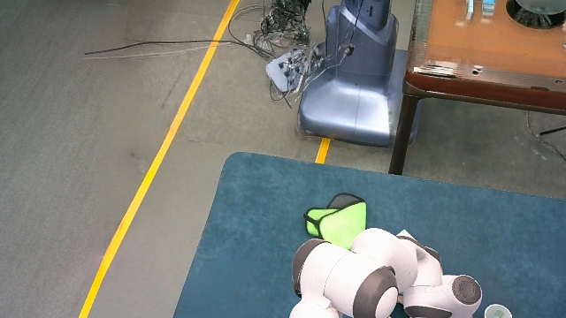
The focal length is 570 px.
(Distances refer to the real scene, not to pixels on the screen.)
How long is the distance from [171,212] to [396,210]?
1.298m

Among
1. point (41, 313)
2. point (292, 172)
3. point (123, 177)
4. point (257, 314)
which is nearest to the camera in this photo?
point (257, 314)

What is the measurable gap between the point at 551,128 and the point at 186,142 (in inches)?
75.53

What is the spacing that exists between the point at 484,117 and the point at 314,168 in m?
1.445

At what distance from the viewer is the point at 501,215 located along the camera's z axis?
181.9cm

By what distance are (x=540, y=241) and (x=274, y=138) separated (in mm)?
1549

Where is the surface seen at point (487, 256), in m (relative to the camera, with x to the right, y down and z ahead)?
(0.629, 0.300, 1.739)

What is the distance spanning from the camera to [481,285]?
168.4 cm

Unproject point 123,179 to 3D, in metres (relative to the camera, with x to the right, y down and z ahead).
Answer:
(-0.816, 0.106, 2.894)

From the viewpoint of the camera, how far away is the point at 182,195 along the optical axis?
2.818 metres

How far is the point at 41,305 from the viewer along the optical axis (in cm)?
251.3

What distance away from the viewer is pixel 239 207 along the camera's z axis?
188.8 centimetres

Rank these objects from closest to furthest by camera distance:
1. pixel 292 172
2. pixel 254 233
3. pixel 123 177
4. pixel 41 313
pixel 254 233 < pixel 292 172 < pixel 41 313 < pixel 123 177

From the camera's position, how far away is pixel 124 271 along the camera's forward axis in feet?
8.494

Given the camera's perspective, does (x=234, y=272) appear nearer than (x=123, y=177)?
Yes

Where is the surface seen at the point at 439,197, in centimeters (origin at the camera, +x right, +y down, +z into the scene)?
(51.9, 12.7, 187.2)

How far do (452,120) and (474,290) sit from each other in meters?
1.838

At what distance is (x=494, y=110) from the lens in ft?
9.971

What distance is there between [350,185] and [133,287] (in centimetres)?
120.0

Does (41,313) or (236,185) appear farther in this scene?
(41,313)

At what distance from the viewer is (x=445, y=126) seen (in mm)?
2992

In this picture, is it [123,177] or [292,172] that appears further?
[123,177]

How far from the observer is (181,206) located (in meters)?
2.782
